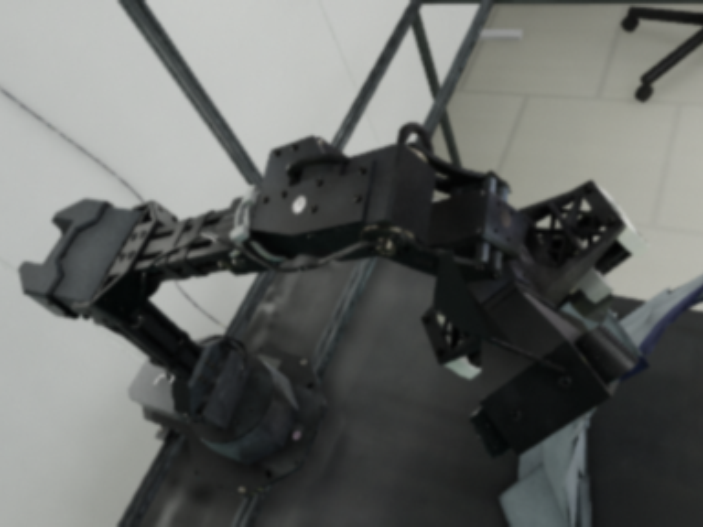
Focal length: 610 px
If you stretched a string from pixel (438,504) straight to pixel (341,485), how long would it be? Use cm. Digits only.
13.6

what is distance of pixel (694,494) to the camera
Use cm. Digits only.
68.1

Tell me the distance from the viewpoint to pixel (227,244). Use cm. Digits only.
37.5

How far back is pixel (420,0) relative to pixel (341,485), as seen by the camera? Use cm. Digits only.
53.6

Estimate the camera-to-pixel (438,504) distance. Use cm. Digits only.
77.5

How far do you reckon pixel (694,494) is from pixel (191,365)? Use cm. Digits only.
60.1

